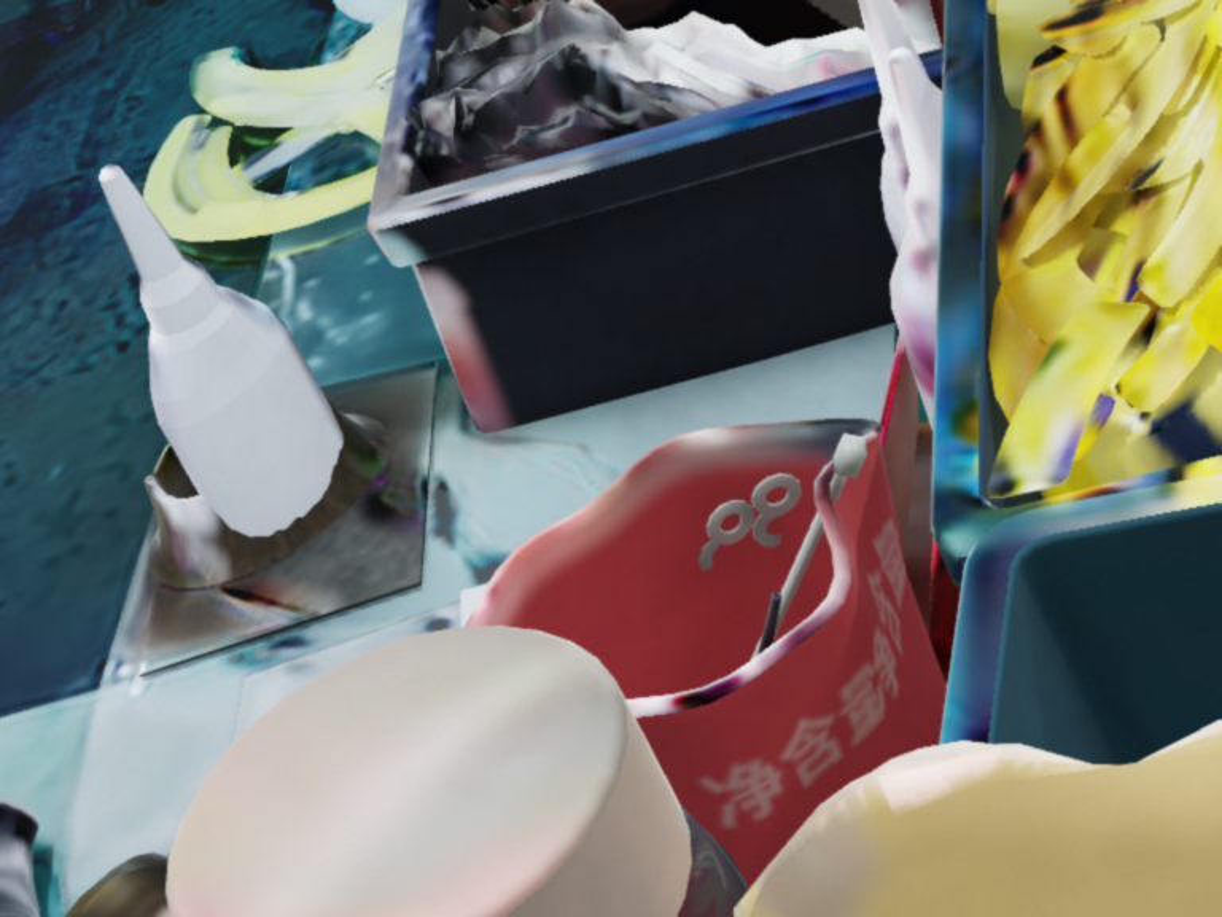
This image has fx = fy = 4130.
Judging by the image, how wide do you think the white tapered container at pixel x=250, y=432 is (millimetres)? about 35 millimetres
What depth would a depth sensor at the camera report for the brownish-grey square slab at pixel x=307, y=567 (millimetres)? about 879 millimetres
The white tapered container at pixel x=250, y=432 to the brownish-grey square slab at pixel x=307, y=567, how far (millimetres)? about 32 millimetres
